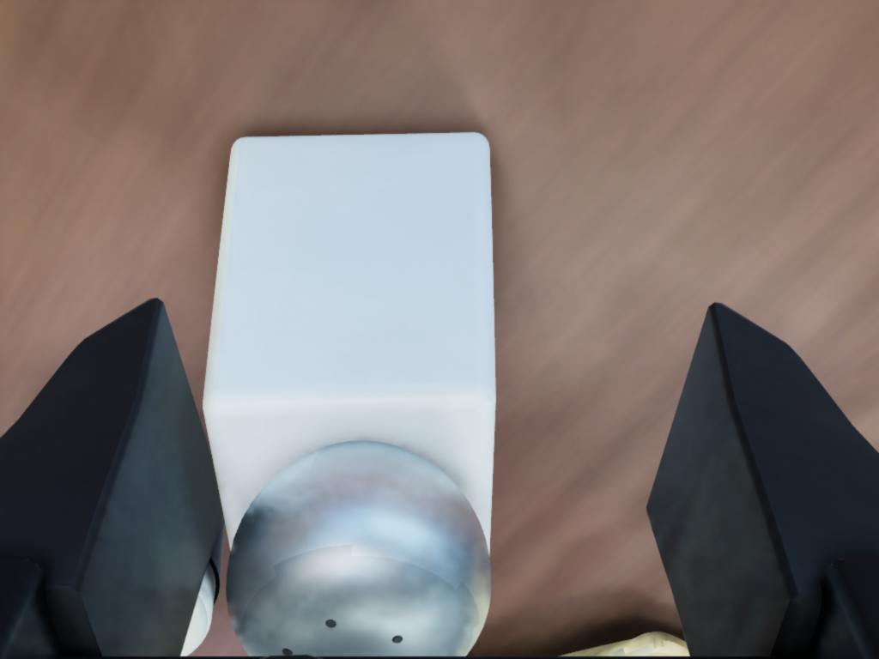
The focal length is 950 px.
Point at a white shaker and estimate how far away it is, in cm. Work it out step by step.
Pixel: (324, 468)
Opposite edges: (203, 394), (495, 394)
Size in pixels = 495 - 203 = 292 px
Real size: about 2.9 cm
Depth = focal length * real size / size in pixels = 950 * 2.9 / 292 = 9.4 cm
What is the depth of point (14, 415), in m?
0.163
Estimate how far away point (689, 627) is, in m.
0.096
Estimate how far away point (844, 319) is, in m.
0.158
